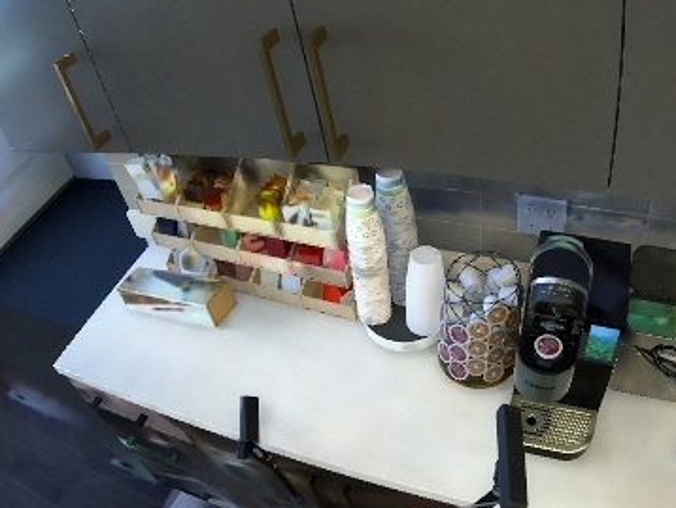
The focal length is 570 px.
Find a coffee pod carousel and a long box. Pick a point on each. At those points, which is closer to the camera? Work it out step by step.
Coffee pod carousel: pixel (491, 342), depth ≈ 114.9 cm
Long box: pixel (169, 287), depth ≈ 167.5 cm
Comparison: 114.9 < 167.5
Closer: coffee pod carousel
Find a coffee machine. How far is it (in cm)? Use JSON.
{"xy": [565, 303], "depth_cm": 89.0}
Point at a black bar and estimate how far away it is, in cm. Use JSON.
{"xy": [250, 420], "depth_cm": 123.5}
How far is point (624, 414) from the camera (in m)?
1.107
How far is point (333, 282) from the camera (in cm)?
142.9
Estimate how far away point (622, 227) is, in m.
1.153
